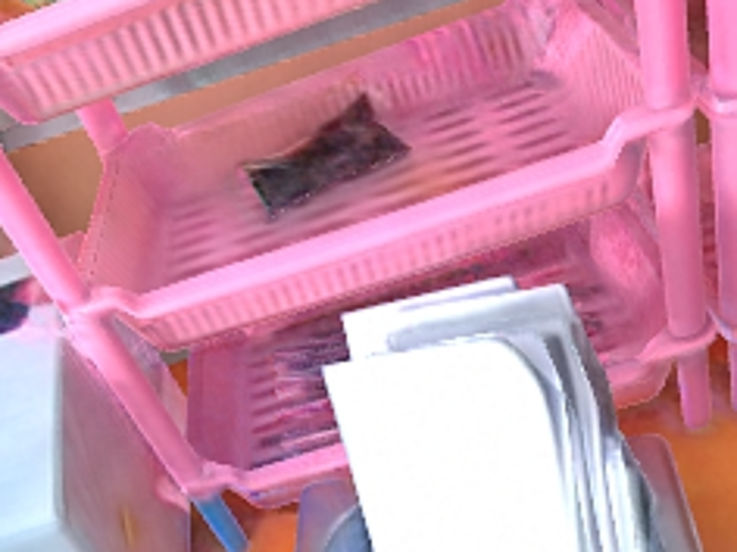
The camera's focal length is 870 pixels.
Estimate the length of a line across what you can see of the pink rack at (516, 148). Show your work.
True size ~ 29.0 cm
Edges: (72, 329), (686, 20)
Apparent size = sqrt((686 - 72)**2 + (329 - 20)**2) = 687 px
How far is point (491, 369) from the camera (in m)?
0.336
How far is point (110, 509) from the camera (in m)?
0.435
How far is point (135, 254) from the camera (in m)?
0.487
